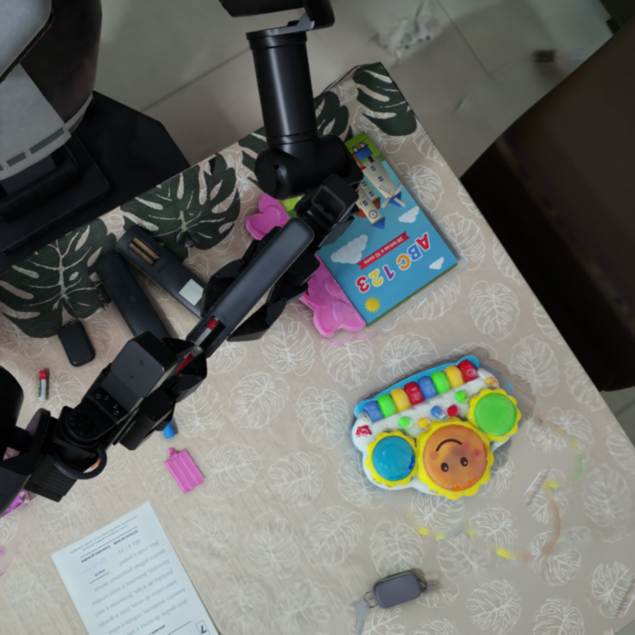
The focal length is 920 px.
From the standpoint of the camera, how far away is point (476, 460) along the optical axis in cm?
130.9

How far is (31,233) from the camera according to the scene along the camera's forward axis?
182.1cm

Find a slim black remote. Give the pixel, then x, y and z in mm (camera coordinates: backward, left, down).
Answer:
(296, 241), at (-1106, 25, -91)

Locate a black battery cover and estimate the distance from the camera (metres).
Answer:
[86,354], 1.338 metres

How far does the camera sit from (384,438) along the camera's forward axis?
131.4cm

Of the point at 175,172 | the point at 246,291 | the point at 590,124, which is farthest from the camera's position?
the point at 175,172

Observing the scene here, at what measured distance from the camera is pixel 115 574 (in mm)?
1295

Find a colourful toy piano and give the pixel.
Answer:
(446,448)

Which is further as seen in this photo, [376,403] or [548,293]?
[548,293]

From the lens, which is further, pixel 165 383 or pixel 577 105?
pixel 577 105

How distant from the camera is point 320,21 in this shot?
47.86 inches

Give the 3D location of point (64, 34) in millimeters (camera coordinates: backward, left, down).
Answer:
(-890, 245, -273)

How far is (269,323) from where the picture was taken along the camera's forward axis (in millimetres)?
1155

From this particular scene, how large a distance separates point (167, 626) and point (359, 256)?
60.4 cm

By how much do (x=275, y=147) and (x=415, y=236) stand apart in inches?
10.81

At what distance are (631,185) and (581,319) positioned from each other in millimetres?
366

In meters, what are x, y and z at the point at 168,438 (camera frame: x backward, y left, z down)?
(-1.325, 0.215, 0.174)

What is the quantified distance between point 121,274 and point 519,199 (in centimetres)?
74.4

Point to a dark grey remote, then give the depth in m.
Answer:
(116, 270), 1.353 m

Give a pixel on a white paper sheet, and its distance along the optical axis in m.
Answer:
(149, 587), 1.296 m

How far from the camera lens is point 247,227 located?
140.2 cm

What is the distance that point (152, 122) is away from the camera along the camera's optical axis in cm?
192.0

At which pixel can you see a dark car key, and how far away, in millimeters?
(395, 590), 1313 millimeters
